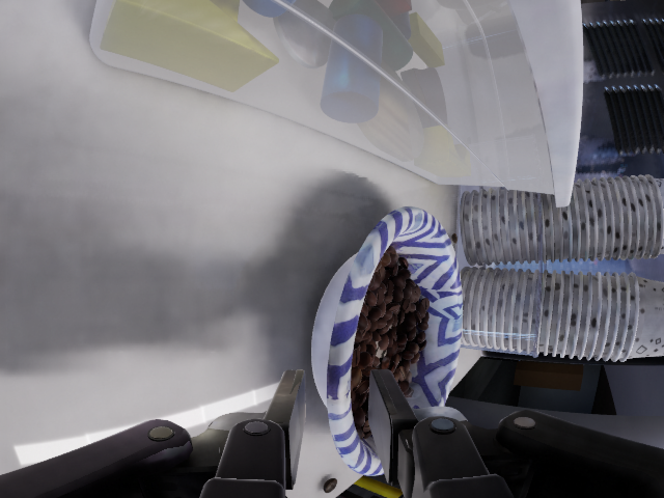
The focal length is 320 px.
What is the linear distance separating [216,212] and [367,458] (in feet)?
0.414

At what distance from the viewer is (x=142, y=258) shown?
95 millimetres

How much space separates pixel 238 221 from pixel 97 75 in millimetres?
79

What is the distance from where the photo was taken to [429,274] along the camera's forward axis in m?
0.214

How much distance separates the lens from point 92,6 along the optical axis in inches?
2.74

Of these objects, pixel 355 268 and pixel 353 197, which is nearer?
pixel 355 268

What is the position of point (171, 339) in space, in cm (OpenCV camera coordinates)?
(-5.7, 3.2, 10.2)

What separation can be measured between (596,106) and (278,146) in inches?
17.10

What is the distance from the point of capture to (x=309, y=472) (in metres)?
0.152

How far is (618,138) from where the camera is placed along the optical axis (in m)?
0.286

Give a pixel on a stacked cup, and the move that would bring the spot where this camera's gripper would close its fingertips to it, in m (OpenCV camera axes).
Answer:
[603,279], offset (0.253, -0.022, 0.126)

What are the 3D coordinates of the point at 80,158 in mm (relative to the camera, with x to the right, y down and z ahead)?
(-79, -28, 77)

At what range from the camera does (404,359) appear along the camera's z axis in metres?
0.218

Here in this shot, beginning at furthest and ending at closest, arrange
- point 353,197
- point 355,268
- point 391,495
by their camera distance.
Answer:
point 391,495 → point 353,197 → point 355,268

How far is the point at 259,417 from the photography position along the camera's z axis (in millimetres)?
71

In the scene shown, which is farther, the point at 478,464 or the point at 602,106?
the point at 602,106

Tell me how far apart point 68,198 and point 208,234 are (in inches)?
2.10

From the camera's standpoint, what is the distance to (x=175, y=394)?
0.101m
